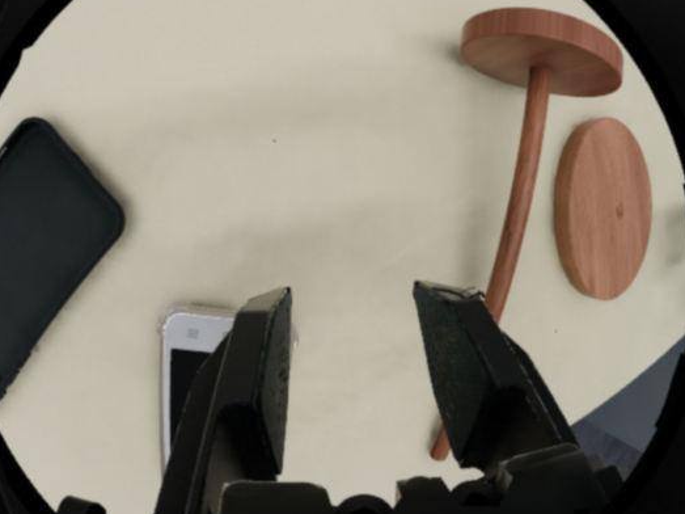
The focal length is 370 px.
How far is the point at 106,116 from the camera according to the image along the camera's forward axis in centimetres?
13.4

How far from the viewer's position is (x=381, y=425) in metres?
0.203

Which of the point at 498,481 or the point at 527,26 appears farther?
the point at 527,26

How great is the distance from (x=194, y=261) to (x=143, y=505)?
15.3 centimetres

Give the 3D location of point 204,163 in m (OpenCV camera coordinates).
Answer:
(-0.061, -0.042, 0.153)

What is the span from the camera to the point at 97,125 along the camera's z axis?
0.437 ft

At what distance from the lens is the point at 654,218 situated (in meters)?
0.287

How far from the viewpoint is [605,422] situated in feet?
2.630

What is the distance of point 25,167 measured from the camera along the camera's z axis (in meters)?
0.121

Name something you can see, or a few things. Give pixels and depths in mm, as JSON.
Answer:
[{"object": "wooden stand", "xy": [519, 33], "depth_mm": 122}]

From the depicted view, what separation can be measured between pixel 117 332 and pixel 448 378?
0.484 feet

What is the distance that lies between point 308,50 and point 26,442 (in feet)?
0.853

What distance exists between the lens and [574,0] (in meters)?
0.218

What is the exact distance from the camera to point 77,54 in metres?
0.123

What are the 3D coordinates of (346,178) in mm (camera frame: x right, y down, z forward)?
(2, -37, 175)

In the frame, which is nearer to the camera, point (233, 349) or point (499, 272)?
point (233, 349)

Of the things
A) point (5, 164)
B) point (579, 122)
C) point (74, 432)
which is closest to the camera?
point (5, 164)

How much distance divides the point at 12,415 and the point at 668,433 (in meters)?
0.240
